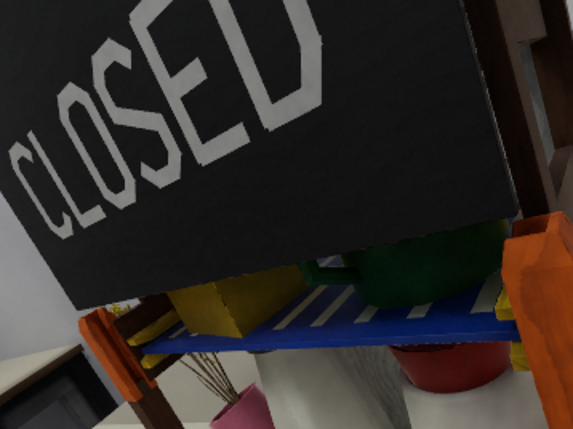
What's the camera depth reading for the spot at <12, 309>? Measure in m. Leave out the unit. 1.505
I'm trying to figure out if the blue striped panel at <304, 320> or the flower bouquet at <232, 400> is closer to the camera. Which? blue striped panel
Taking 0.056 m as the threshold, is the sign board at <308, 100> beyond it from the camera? Yes.
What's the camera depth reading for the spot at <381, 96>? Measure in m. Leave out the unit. 0.079
